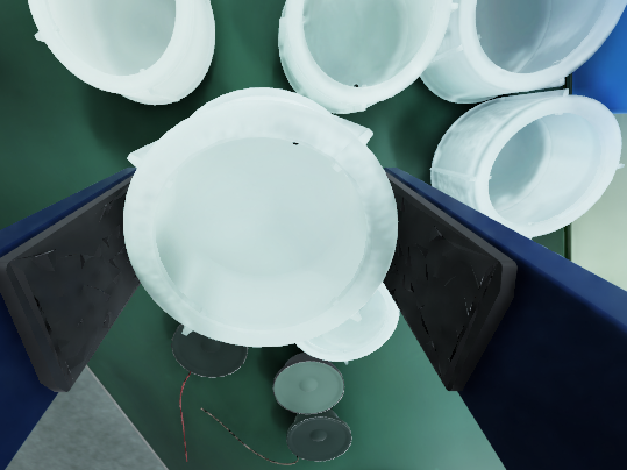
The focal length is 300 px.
(1) Taking depth into account, what's the distance between the white plastic cup at (227,229) and the dark disc at (306,433)?
[1] 30 centimeters
[2] 21 centimeters
[3] 42 centimeters
[4] 15 centimeters
Solution: [2]
(2) Quick check: width of the white plastic cup at (227,229)?
[1] 6 centimeters
[2] 10 centimeters
Solution: [1]
(3) the depth at the white plastic cup at (227,229)?
[1] 17 centimeters
[2] 10 centimeters
Solution: [2]
